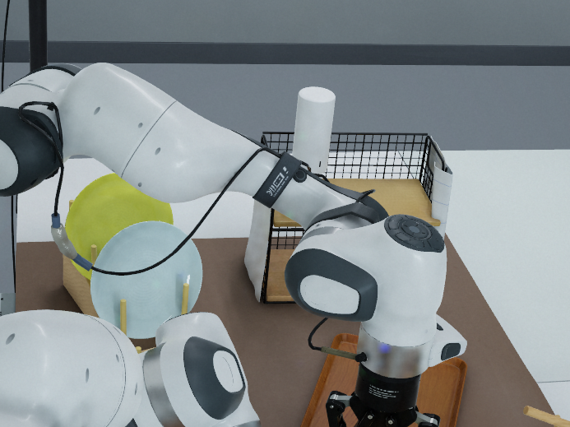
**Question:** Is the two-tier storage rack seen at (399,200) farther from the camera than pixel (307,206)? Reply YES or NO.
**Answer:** YES

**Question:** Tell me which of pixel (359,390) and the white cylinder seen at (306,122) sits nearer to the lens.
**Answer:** pixel (359,390)

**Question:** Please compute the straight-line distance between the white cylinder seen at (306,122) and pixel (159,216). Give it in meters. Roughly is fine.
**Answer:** 0.3

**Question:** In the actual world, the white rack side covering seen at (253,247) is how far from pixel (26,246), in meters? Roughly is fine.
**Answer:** 0.4

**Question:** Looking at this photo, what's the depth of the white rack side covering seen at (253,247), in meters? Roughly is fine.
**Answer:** 2.0

